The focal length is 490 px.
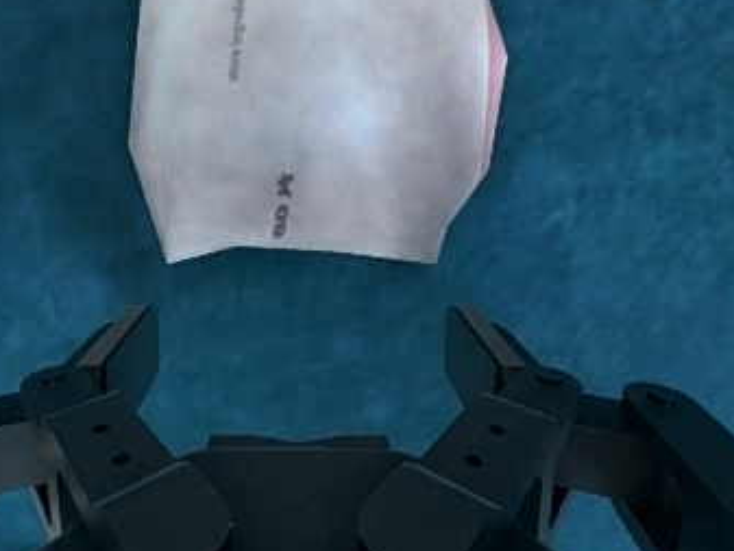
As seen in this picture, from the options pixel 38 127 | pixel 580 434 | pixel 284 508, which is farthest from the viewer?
pixel 38 127

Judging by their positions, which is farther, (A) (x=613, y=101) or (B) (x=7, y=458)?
(A) (x=613, y=101)

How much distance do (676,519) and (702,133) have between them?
0.399 feet

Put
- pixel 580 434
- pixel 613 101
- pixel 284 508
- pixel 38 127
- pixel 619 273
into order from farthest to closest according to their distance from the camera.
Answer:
pixel 619 273, pixel 613 101, pixel 38 127, pixel 580 434, pixel 284 508

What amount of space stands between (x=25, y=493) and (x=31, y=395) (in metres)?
0.13

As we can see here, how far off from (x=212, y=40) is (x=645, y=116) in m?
0.14

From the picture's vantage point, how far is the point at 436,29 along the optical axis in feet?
0.39

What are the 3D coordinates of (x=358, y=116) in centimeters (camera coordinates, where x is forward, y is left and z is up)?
(11.9, 0.3, 4.1)

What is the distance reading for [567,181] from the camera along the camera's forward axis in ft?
0.56

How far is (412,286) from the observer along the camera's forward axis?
0.574 ft

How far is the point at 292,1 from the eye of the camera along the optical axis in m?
0.11

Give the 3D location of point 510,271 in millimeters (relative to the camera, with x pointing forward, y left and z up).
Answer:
(178, -46, 4)

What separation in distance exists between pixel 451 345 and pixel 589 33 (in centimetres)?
10.5

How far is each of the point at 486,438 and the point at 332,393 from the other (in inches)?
4.27

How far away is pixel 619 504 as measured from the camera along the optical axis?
0.11 m

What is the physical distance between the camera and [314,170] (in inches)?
4.84

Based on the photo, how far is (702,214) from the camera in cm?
17.9

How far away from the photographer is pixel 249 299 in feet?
0.55

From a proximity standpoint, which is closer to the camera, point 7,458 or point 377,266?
point 7,458

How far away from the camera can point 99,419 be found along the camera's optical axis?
0.08m

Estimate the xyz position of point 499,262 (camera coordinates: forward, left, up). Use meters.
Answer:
(0.176, -0.043, 0.007)

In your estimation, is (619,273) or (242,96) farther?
(619,273)

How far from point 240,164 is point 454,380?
8.4 cm
